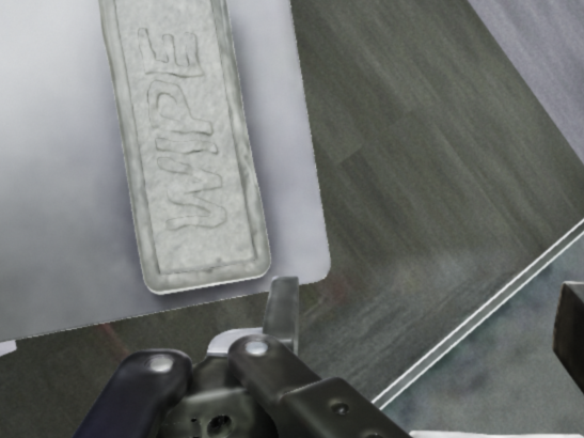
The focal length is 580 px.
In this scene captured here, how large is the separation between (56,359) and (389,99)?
2.926 ft

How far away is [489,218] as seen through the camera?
52.10 inches

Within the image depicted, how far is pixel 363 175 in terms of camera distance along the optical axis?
128.6 cm

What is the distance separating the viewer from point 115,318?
24.8 cm

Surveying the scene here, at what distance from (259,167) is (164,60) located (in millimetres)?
61

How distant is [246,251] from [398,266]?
108.4 cm

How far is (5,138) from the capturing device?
0.816 ft

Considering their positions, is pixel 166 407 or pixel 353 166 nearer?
pixel 166 407

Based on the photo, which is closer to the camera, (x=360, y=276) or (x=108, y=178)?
(x=108, y=178)

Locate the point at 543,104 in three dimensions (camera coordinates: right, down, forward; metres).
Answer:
(0.603, -0.275, 1.372)

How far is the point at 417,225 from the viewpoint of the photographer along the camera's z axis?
129.5 centimetres

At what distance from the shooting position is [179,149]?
230 millimetres

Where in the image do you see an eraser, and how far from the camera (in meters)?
(210, 166), 0.231 meters

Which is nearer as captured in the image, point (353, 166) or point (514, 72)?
point (353, 166)

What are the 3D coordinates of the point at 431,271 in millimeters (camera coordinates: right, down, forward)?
(315, 119, 1290)

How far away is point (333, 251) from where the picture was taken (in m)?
1.26

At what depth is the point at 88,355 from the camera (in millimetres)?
1164

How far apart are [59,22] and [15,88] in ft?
0.11
